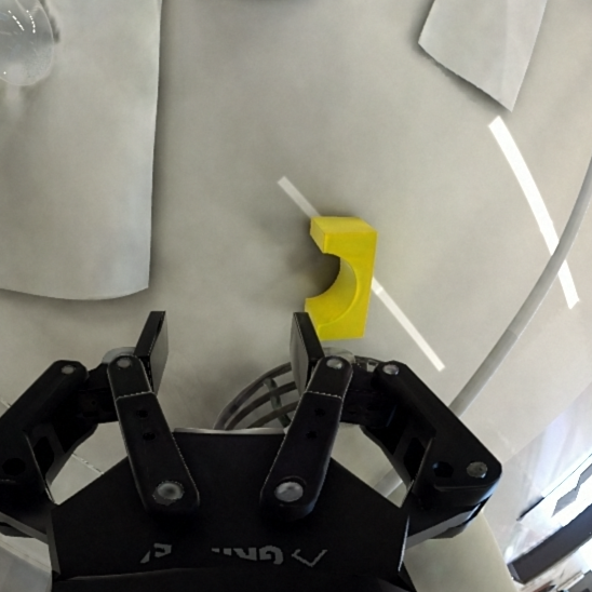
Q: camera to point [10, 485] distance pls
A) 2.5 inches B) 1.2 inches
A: A
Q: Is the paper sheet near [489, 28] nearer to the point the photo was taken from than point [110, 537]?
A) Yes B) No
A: B
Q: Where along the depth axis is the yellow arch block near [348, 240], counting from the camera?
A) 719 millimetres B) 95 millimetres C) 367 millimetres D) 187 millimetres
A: D
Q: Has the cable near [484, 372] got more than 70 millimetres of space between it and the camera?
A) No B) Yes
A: B
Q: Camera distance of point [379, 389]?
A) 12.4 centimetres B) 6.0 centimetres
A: A
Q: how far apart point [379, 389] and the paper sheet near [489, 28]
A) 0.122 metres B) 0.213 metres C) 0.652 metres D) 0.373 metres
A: B
